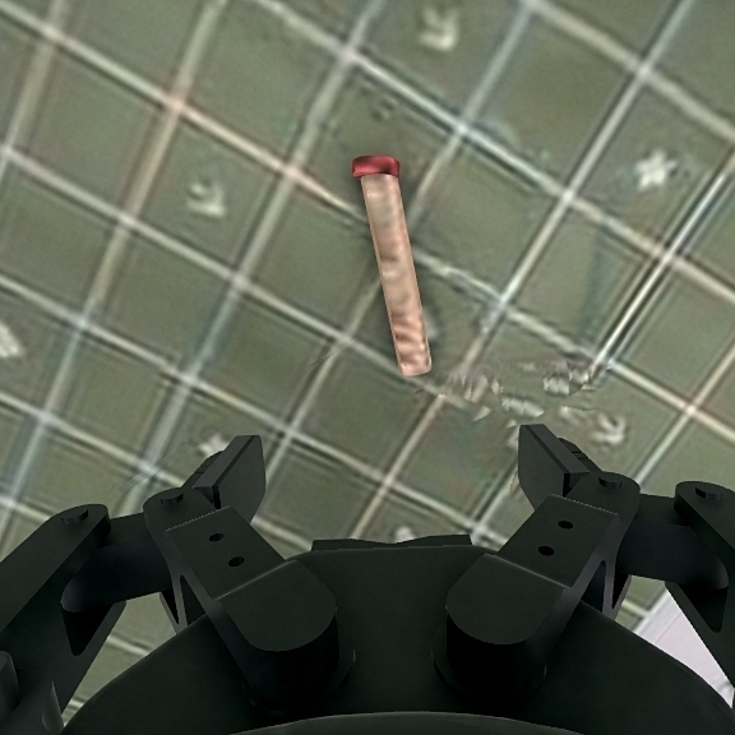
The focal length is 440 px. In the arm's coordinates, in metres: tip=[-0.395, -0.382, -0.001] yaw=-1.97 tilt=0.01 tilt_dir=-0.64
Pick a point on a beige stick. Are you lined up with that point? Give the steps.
Beige stick: pixel (380, 200)
Going straight down, the gripper lands at: (389, 409)
Gap right in the picture ≈ 0.001 m
Gap up in the picture ≈ 0.085 m
Picture right, in the arm's axes = (cos(yaw), sin(yaw)) = (cos(-1.97), sin(-1.97)) = (-0.389, -0.921)
Picture up, in the arm's axes = (-sin(yaw), cos(yaw)) = (0.921, -0.389)
Move = gap right · picture right + gap up · picture up = 0.001 · (-0.389, -0.921) + 0.085 · (0.921, -0.389) = (0.078, -0.034) m
Target = tip + move = (-0.395, -0.382) + (0.078, -0.034) = (-0.317, -0.416) m
Distance to move = √(0.078² + (-0.034)²) = 0.085 m
Lined up (within 0.02 m)? 0.085 ≥ 0.02, so no
